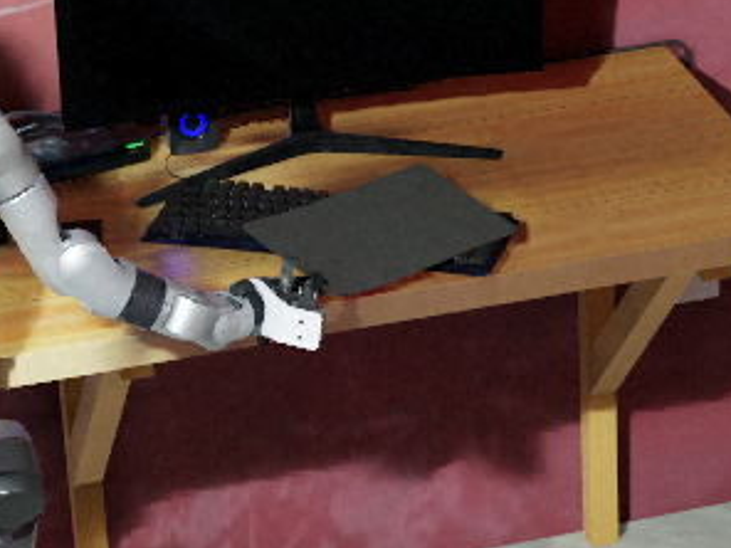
<question>the monitor near (181,11) further than 6 meters from cam
Answer yes or no.</question>
<answer>no</answer>
<question>What's the spatial distance between the monitor near (181,11) and the keyboard near (213,223) in metres? Number only.</question>
<answer>0.27</answer>
<question>How far into the scene is the keyboard near (213,223), counting from the camera in metres? Number only.</question>
<answer>4.45</answer>
<question>Estimate how far from the lens the spot at (211,45) is. (in metres) Number only.</question>
<answer>4.52</answer>
<question>Looking at this photo, what's the depth of the spot at (218,248) in metres? Number only.</question>
<answer>4.42</answer>
<question>Taking depth into account, what's the distance between the spot at (263,223) and the spot at (13,151) in metres? Number only.</question>
<answer>0.50</answer>
<question>What distance is there between the spot at (216,302) and the spot at (492,270) in metres? Number only.</question>
<answer>0.38</answer>
<question>I want to know how far the spot at (263,223) is from the camera. (in metres) Number only.</question>
<answer>4.40</answer>
